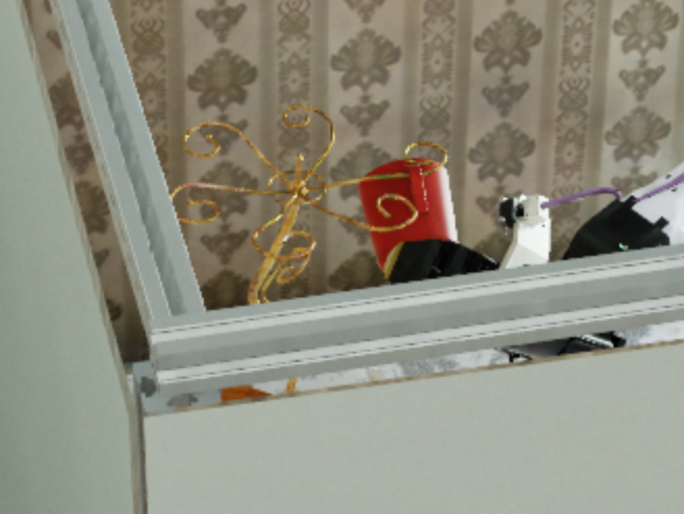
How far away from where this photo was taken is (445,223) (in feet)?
9.485

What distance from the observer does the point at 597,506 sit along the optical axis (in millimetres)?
1786

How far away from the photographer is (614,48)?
3205 mm

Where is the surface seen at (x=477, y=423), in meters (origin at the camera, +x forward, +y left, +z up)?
(1.727, -0.072, -0.088)

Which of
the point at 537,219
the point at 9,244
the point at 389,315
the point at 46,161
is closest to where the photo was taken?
the point at 389,315

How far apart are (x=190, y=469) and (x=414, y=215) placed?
1.144 meters

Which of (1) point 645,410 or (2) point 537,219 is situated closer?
(1) point 645,410

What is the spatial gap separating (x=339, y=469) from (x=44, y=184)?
32.6 cm

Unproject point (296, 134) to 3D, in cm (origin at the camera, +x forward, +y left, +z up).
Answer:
(317.9, 4.5, 12.0)

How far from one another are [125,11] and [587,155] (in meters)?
0.524

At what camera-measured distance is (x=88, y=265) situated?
180.8 centimetres

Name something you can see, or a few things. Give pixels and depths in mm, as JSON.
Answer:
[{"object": "ornament stand", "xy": [300, 194], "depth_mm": 2878}]

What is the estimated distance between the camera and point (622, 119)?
3264 millimetres

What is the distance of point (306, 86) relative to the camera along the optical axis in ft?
10.322

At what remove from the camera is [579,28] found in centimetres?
317.9

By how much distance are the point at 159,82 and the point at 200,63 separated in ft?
0.143

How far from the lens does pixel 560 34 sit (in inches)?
125.14

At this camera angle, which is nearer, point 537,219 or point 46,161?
point 46,161
